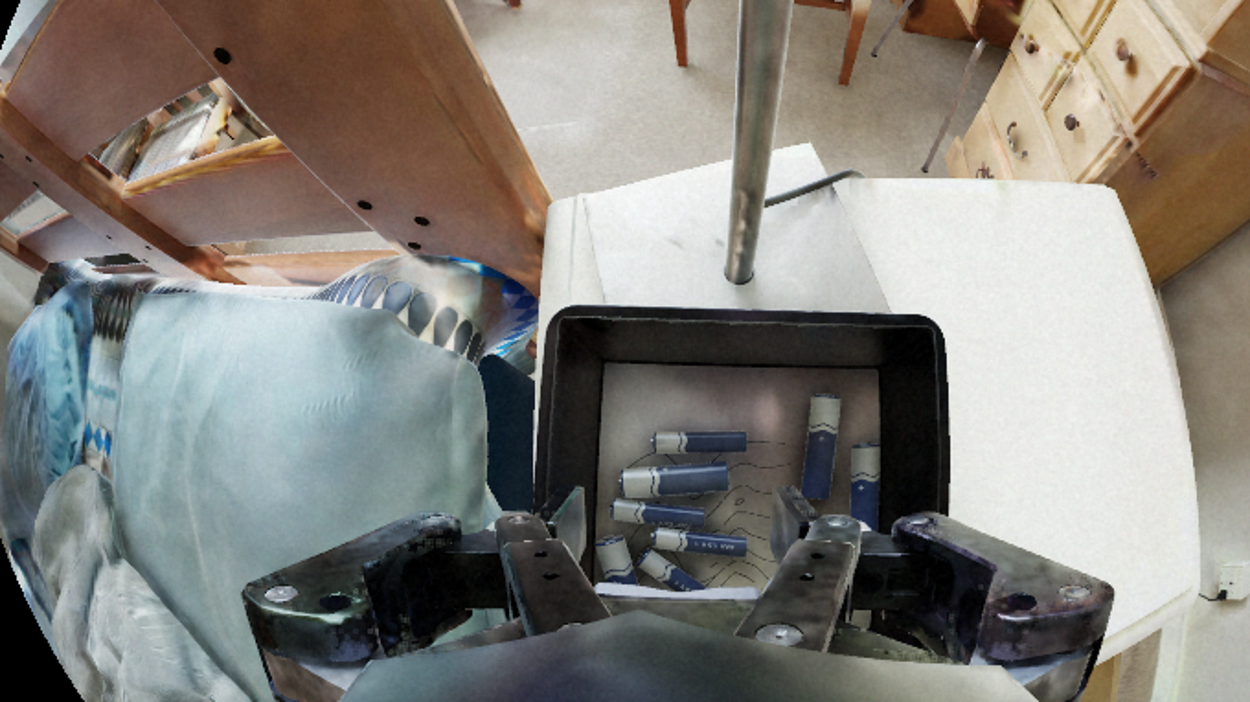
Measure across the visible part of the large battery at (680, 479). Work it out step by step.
Physical span ≈ 4.9 cm
Opposite edges: (619, 484), (729, 476)
Apparent span = √((729 − 619)² + (484 − 476)²) = 110 px
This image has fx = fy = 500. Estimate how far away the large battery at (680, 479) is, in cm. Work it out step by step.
Depth = focal length × physical span / apparent span = 500 × 4.9 / 110 = 22.3 cm
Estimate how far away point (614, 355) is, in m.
0.235
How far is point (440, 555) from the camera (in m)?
0.090
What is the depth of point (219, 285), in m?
0.416
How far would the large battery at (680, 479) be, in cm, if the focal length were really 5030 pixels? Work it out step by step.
Depth = focal length × physical span / apparent span = 5030 × 4.9 / 110 = 224.1 cm
